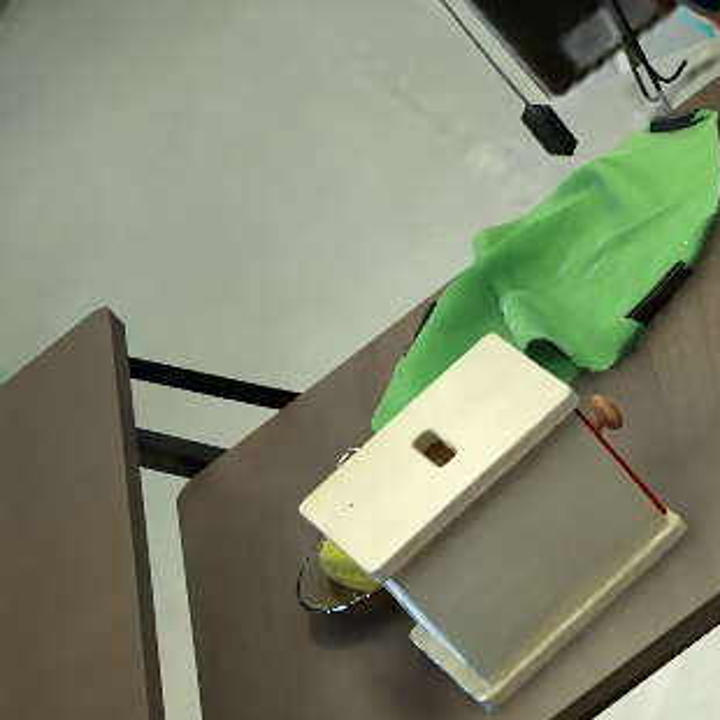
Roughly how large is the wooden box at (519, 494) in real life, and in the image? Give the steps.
True size: about 14.2 cm
Edge pixels: (401, 603), (589, 431)
Size in pixels = sqrt((589 - 401)^2 + (603 - 431)^2) = 255 px
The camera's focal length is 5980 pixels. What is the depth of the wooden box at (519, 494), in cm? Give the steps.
Depth = focal length * true size / size in pixels = 5980 * 14.2 / 255 = 333.0 cm
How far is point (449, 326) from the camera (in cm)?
366.3
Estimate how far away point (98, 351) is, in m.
3.713
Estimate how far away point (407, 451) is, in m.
3.326
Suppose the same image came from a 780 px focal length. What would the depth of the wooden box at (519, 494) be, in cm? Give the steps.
Depth = focal length * true size / size in pixels = 780 * 14.2 / 255 = 43.4 cm
